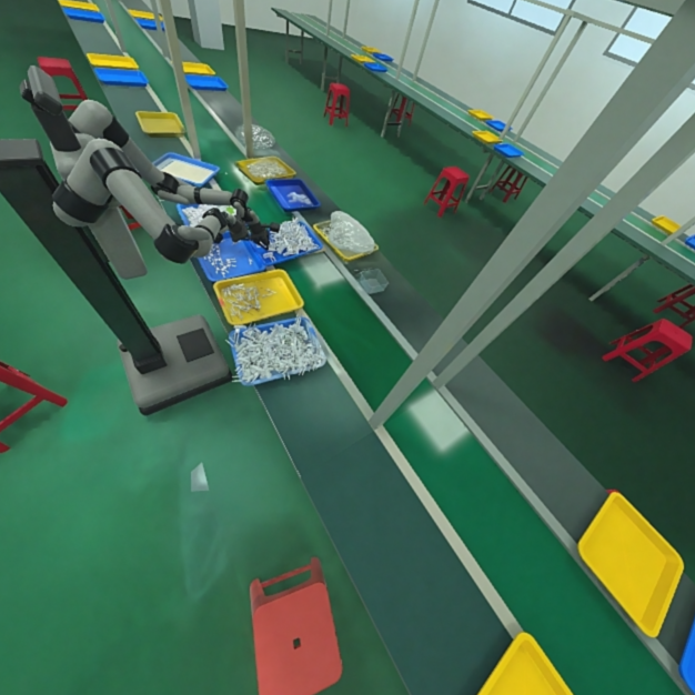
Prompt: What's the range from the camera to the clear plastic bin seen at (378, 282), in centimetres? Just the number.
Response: 146

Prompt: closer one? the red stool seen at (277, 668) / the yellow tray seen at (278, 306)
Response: red stool

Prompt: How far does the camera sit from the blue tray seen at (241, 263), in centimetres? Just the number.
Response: 134

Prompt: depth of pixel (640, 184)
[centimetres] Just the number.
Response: 50

